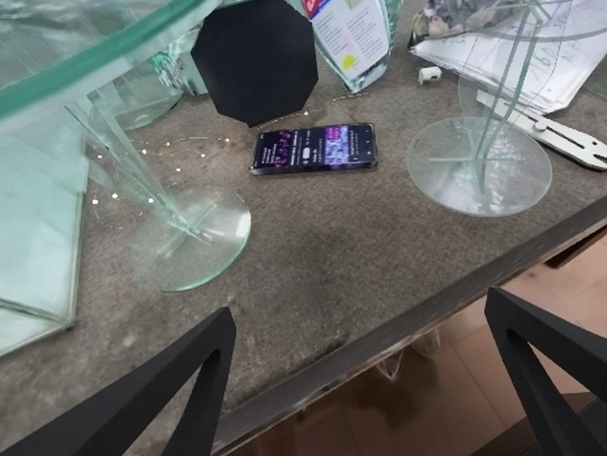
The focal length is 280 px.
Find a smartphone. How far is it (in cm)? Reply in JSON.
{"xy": [290, 152], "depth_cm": 34.8}
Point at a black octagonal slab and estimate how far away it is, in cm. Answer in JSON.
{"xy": [256, 77], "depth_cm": 34.9}
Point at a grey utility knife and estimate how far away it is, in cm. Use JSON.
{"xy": [556, 143], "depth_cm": 31.3}
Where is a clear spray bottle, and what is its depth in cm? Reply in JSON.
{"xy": [351, 54], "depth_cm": 38.6}
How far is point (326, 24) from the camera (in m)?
0.357
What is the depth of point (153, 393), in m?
0.069
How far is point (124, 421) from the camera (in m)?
0.060
